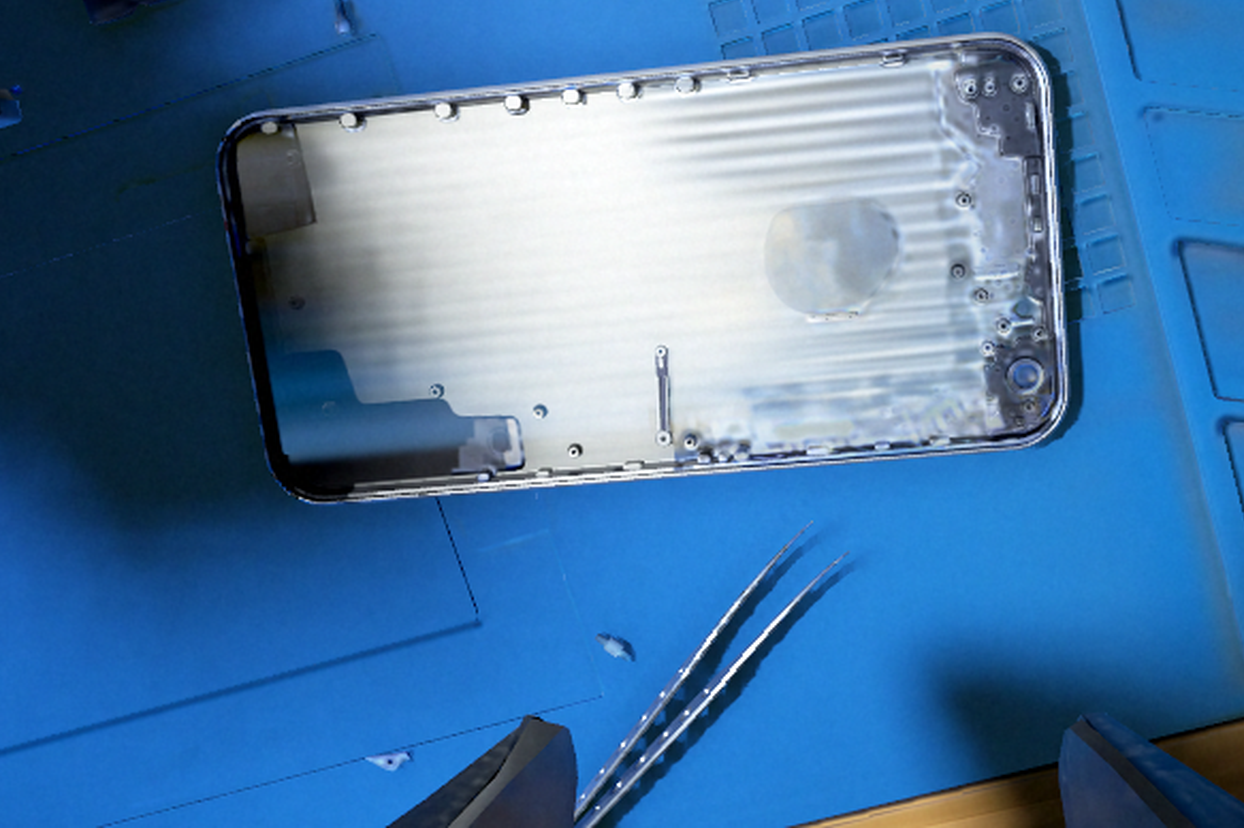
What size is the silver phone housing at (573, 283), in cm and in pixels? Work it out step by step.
Actual size ≈ 15.9 cm
Endpoints: (241, 317), (1060, 235)
Size in pixels = √((1060 − 241)² + (317 − 235)²) = 823 px
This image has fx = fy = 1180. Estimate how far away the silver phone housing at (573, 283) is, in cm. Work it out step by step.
Depth = focal length × actual size / size in pixels = 1180 × 15.9 / 823 = 22.8 cm
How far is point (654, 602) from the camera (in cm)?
24.0
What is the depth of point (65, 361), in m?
0.24
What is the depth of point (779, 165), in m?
0.22
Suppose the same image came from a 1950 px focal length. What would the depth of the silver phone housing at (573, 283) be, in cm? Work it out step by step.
Depth = focal length × actual size / size in pixels = 1950 × 15.9 / 823 = 37.7 cm
